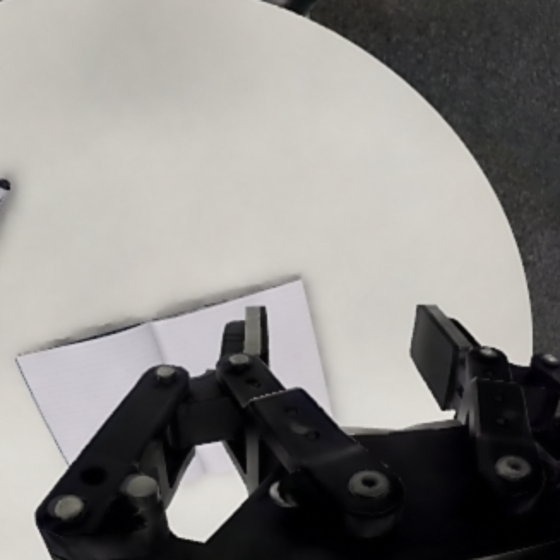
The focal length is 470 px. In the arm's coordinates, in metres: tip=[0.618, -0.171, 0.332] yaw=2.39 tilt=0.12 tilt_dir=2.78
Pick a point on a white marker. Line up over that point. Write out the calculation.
White marker: pixel (4, 190)
Spot straight below the gripper: (248, 205)
Error right in the picture ≈ -0.260 m
Error up in the picture ≈ 0.031 m
Picture right, in the arm's axes = (cos(yaw), sin(yaw)) = (cos(2.39), sin(2.39)) = (-0.731, 0.683)
Picture up, in the arm's axes = (-sin(yaw), cos(yaw)) = (-0.683, -0.731)
Move = error right × picture right + error up × picture up = -0.260 × (-0.731, 0.683) + 0.031 × (-0.683, -0.731) = (0.169, -0.200) m
Target = tip + move = (0.618, -0.171) + (0.169, -0.200) = (0.787, -0.371) m
Distance to move = √(0.169² + (-0.200)²) = 0.262 m
Lined up already (within 0.02 m)? 0.262 ≥ 0.02, so no
